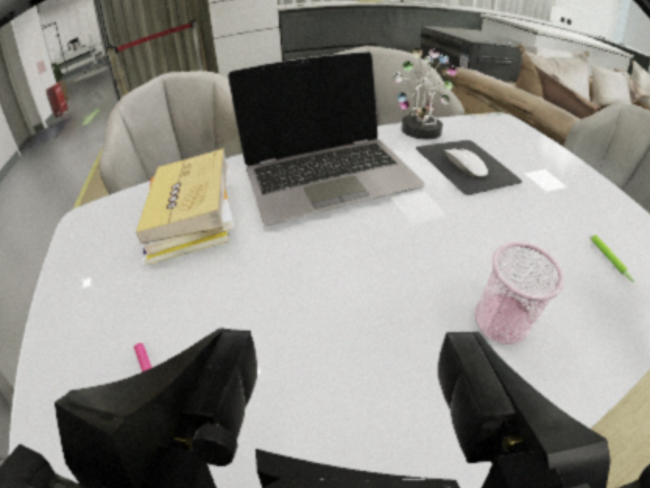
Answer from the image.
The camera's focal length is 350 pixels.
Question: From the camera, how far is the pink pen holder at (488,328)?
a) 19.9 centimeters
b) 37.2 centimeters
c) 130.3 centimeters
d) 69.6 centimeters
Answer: b) 37.2 centimeters

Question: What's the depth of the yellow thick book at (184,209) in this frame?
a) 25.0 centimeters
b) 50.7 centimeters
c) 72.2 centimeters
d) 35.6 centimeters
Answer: b) 50.7 centimeters

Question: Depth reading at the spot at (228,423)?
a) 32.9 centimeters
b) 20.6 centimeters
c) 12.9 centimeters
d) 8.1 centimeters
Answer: d) 8.1 centimeters

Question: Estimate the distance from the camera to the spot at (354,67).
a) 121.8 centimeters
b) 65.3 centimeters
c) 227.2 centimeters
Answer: b) 65.3 centimeters

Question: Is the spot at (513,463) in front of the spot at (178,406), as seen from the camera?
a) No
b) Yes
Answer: b) Yes

